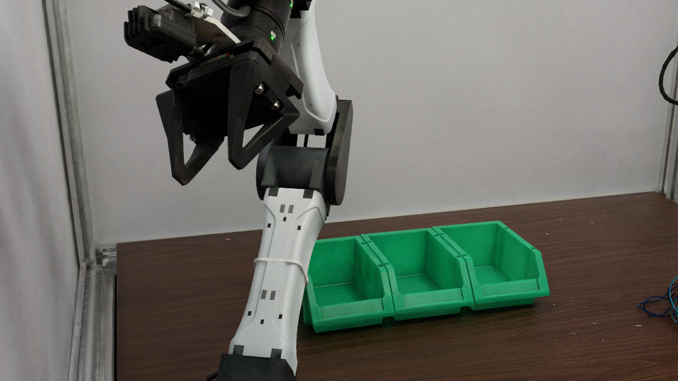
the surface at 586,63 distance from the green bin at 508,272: 0.6 meters
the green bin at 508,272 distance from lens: 1.4 meters
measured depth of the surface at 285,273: 0.9 meters
